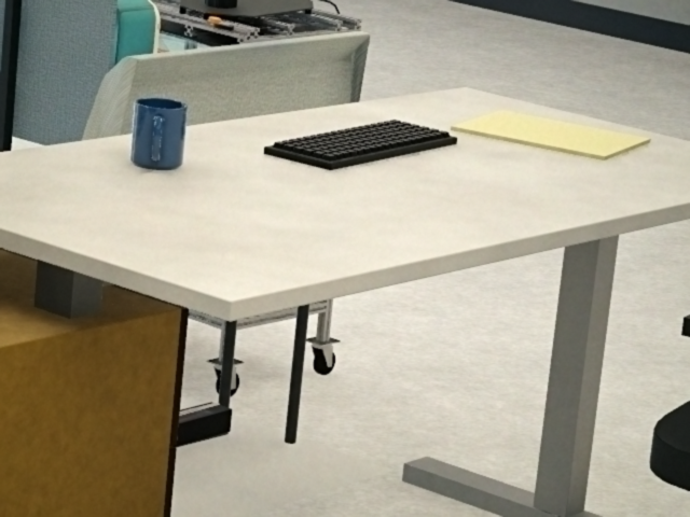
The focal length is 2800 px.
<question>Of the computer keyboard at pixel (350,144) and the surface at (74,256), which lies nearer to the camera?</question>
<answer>surface at (74,256)</answer>
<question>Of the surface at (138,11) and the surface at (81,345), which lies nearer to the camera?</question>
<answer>surface at (81,345)</answer>
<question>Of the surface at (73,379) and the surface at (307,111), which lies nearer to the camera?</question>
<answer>surface at (73,379)</answer>
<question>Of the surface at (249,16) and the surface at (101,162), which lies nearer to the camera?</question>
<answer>surface at (101,162)</answer>
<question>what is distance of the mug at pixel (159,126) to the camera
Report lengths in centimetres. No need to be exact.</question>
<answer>414</answer>
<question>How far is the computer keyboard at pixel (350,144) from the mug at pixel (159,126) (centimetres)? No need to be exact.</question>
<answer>39</answer>
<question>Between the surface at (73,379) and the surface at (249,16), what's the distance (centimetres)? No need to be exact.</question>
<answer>175</answer>
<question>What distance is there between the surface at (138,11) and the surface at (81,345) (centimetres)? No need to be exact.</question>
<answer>127</answer>
